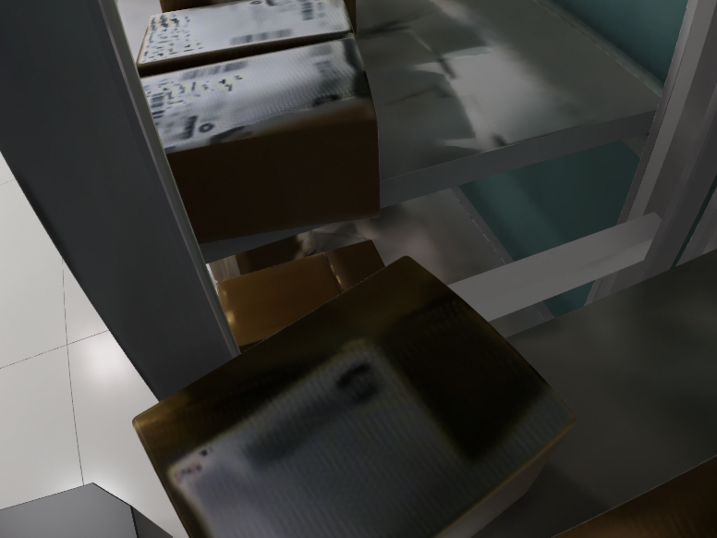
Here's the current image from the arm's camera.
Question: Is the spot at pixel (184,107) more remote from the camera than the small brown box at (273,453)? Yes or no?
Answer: yes

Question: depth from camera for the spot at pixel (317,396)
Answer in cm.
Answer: approximately 17.5 cm

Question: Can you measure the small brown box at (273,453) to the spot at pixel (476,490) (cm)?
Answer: approximately 6.0 cm

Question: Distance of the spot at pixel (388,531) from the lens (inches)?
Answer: approximately 5.8 in

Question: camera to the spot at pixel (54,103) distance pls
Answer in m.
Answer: approximately 0.111 m

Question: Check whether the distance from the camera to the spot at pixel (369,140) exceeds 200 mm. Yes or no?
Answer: yes

